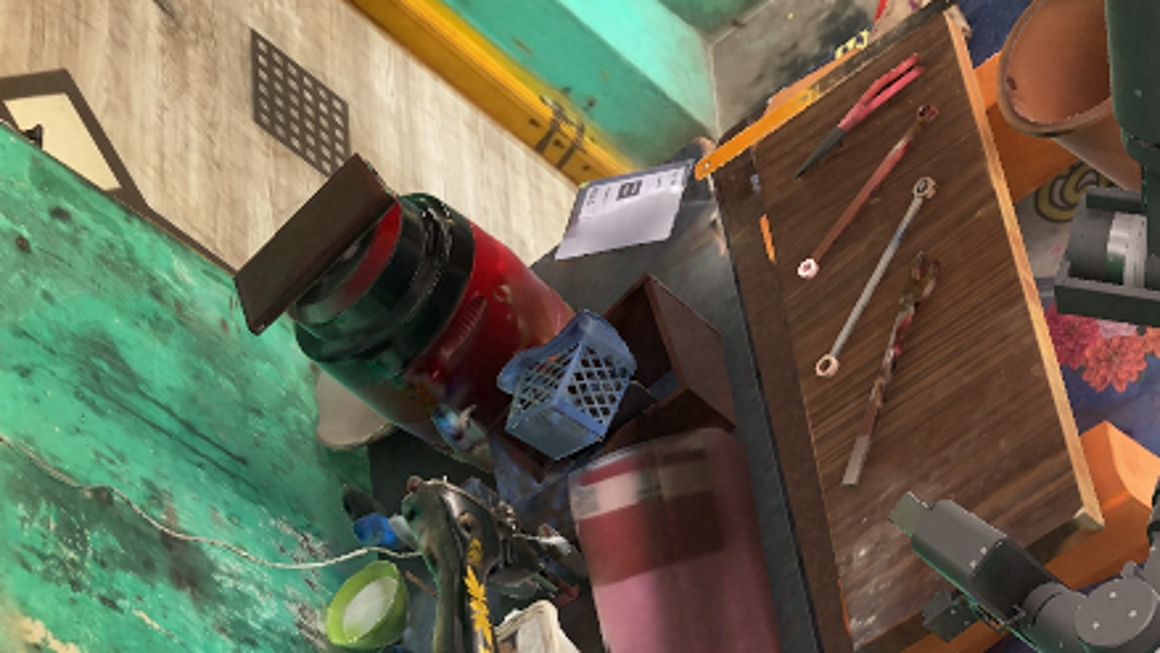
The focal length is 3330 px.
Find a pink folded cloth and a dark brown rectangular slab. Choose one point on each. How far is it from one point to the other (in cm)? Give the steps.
Pink folded cloth: at (653, 604), depth ≈ 283.7 cm
Dark brown rectangular slab: at (273, 294), depth ≈ 306.0 cm
Difference in the image plane ≈ 43.6 cm
Depth difference = 306.0 − 283.7 = 22.3 cm
Straight-line distance = √(difference in the image plane² + depth difference²) = √(43.6² + 22.3²) = 49.0 cm
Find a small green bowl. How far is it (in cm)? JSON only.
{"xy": [363, 596], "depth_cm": 313.9}
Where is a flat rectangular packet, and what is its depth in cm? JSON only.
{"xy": [611, 204], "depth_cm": 328.4}
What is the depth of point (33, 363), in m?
3.013
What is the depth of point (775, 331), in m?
3.001
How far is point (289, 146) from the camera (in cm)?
396.0
